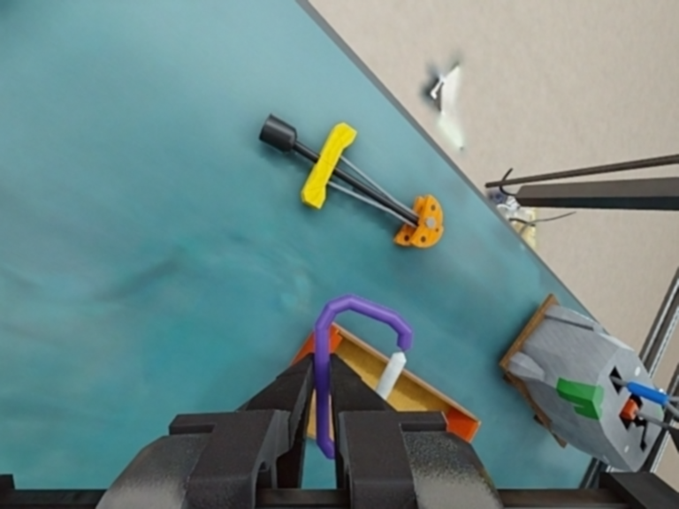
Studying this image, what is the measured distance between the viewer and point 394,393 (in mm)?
271

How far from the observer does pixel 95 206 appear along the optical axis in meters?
0.169

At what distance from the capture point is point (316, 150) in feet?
0.715

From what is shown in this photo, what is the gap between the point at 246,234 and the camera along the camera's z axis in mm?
204

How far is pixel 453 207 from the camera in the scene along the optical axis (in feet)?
0.912

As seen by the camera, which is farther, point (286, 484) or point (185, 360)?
point (185, 360)

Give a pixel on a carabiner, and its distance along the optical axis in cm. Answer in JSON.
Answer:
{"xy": [369, 307], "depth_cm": 12.4}

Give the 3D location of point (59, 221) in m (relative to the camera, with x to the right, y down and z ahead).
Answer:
(-0.166, -0.020, 0.163)

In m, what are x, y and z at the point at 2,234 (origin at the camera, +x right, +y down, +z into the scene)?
(-0.190, -0.011, 0.154)

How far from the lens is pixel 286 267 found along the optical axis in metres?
0.218

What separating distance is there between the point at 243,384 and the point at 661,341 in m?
0.667

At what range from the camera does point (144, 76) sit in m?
0.171

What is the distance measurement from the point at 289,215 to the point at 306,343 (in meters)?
0.106

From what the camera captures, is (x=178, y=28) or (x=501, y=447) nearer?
(x=178, y=28)

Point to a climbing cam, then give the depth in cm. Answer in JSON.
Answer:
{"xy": [426, 222], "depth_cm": 22.6}

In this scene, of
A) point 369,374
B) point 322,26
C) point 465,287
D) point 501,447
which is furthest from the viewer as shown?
point 501,447

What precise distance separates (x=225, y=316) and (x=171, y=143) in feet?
0.408

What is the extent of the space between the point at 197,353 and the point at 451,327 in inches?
9.59

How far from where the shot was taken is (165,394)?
195 millimetres

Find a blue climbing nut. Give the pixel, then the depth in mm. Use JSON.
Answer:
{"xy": [659, 398], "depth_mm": 237}

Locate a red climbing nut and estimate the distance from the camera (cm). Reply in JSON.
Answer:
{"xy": [633, 411], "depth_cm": 27.9}
